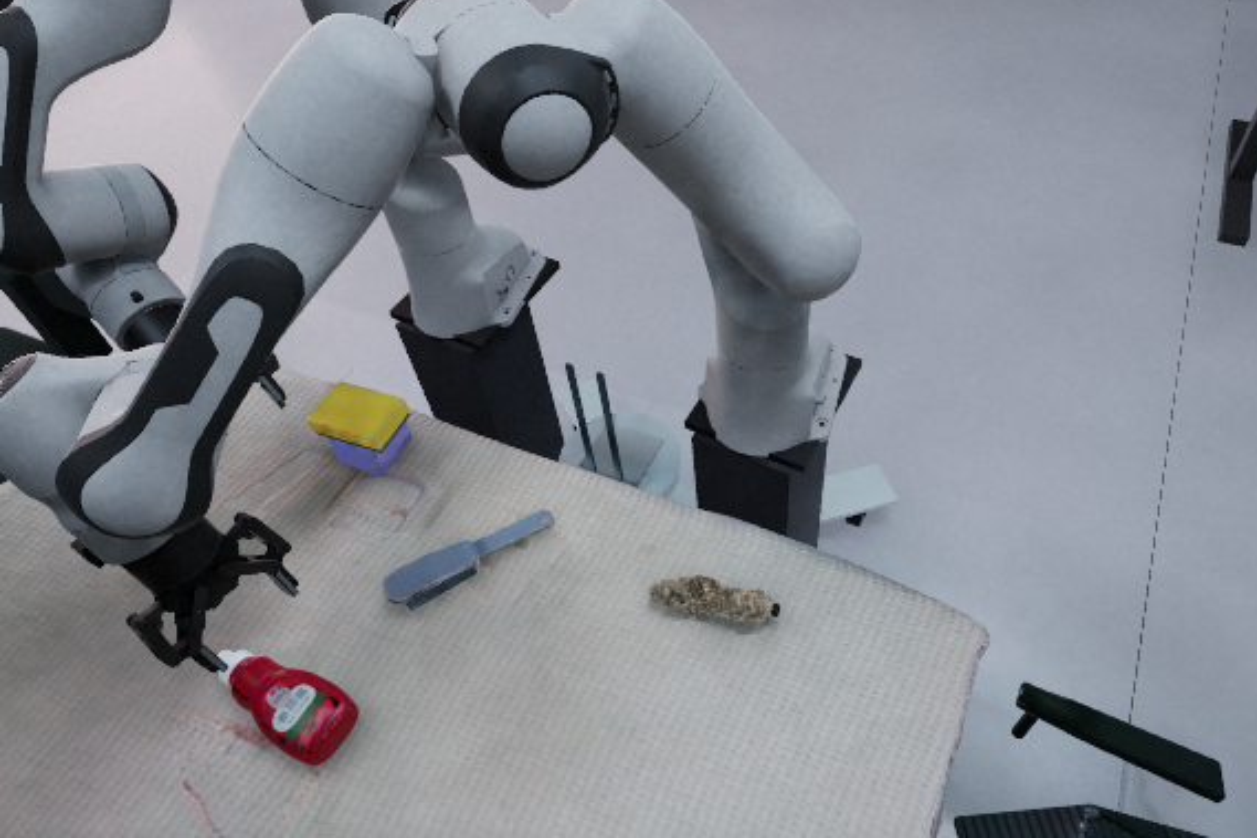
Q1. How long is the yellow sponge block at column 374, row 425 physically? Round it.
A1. about 11 cm

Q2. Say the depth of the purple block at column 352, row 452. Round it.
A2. about 112 cm

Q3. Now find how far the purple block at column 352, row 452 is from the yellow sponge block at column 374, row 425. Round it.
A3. about 7 cm

